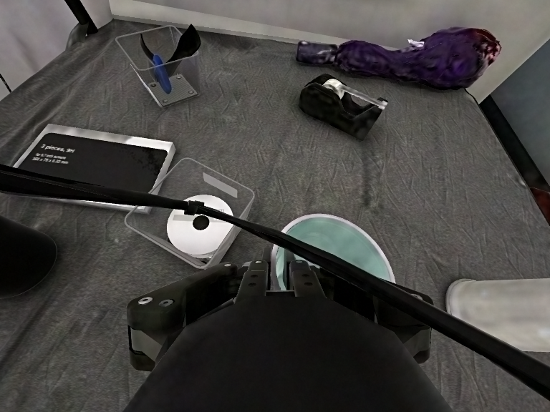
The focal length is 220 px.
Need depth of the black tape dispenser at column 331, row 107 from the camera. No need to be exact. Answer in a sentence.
The camera sees the black tape dispenser at column 331, row 107 at a depth of 0.39 m.
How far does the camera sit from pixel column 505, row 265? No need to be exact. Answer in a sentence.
In camera coordinates, pixel column 505, row 265 has a depth of 0.33 m.
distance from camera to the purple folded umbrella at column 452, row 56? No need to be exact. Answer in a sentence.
The scene depth at the purple folded umbrella at column 452, row 56 is 0.46 m.
